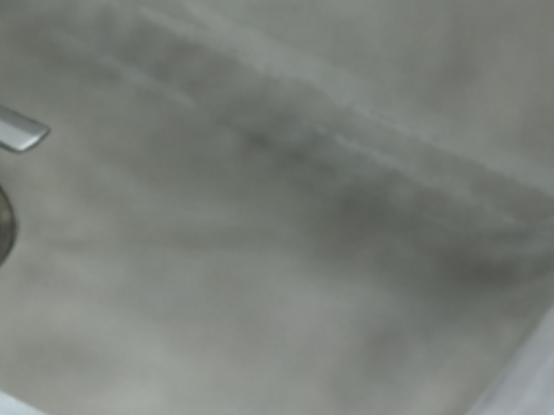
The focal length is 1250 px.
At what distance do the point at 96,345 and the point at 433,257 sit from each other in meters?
0.151

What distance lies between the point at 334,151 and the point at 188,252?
95 mm

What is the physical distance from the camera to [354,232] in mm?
531

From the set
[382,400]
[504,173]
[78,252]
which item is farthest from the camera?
[504,173]

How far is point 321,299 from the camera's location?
49.3 centimetres

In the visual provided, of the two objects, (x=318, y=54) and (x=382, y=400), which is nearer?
(x=382, y=400)

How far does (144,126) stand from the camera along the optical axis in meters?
0.571

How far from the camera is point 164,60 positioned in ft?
1.958

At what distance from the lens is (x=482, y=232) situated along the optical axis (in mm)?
537

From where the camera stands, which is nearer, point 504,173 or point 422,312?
point 422,312

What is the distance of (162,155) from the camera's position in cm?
55.5

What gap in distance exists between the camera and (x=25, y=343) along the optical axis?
448 mm

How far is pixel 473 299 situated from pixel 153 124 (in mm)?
167

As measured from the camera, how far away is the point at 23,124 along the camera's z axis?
36.6cm

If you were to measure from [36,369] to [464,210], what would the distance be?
0.203m

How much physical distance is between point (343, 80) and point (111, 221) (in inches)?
5.04

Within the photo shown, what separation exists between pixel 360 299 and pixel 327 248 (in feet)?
0.104

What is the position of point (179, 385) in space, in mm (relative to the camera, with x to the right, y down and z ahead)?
(-34, 63, 444)

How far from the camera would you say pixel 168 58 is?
597mm

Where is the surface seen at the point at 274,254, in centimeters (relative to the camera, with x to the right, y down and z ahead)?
(-0.1, 1.9, 51.1)

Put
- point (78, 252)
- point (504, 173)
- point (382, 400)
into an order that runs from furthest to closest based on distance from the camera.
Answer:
point (504, 173), point (78, 252), point (382, 400)

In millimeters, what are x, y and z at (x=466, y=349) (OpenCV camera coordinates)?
(69, 52, 475)
